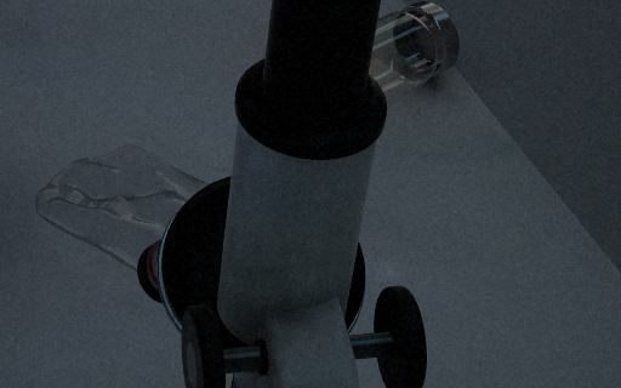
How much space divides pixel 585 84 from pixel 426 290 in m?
0.203

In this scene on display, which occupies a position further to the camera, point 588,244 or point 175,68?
point 175,68

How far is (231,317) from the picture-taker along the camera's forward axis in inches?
19.32

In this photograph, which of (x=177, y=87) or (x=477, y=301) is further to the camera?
(x=177, y=87)

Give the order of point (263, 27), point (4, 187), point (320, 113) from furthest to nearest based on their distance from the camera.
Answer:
point (263, 27), point (4, 187), point (320, 113)

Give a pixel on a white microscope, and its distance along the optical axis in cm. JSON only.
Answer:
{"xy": [256, 237], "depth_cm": 46.6}

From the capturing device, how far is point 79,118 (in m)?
0.859

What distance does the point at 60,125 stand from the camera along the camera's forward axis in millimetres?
853

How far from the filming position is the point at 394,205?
836mm

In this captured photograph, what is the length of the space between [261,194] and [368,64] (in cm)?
4.4

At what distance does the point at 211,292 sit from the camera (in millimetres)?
506

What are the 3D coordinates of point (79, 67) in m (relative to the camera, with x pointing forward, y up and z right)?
(0.891, 0.063, -0.115)

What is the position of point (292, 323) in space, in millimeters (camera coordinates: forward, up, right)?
(476, -34, -5)

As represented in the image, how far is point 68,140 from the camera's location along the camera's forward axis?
0.845 meters

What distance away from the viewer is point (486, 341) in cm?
77.1

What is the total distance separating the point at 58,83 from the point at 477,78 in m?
0.215

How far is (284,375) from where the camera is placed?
0.466 m

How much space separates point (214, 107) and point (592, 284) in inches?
8.12
